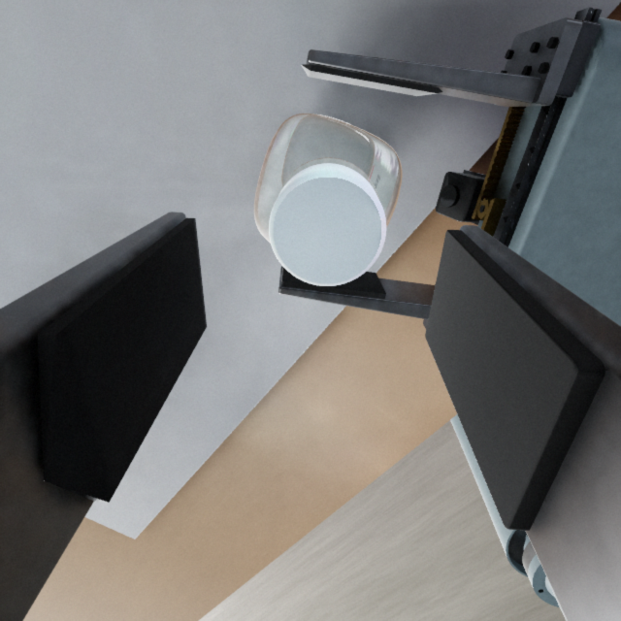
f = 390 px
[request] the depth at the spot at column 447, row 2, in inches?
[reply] 10 in.
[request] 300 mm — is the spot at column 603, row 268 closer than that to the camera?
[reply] Yes.
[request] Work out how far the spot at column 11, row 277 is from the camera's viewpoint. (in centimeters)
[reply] 35 cm.
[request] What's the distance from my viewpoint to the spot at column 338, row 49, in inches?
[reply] 10 in.
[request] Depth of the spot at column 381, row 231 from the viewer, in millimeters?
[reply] 120 mm.
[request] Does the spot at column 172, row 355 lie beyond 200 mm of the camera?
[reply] No.
